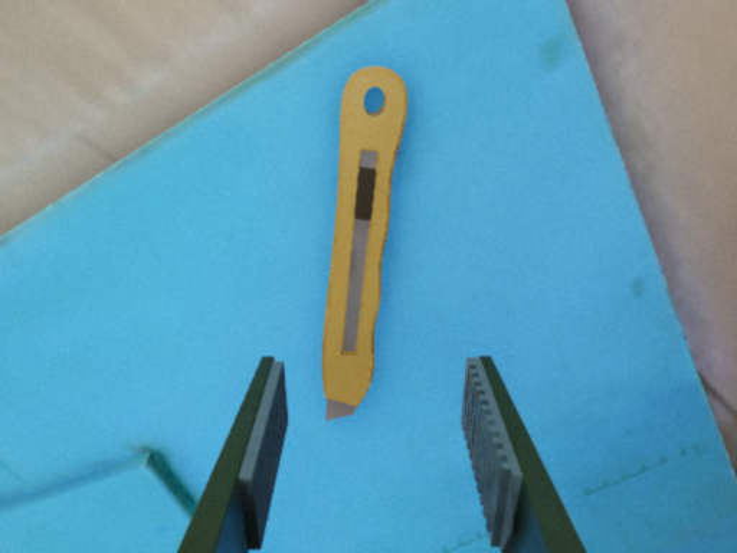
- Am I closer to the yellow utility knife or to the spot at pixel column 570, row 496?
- the yellow utility knife
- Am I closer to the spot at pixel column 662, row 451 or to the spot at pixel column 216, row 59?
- the spot at pixel column 216, row 59
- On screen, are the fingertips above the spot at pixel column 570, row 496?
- yes
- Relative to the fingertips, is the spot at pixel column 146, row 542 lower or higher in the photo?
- lower
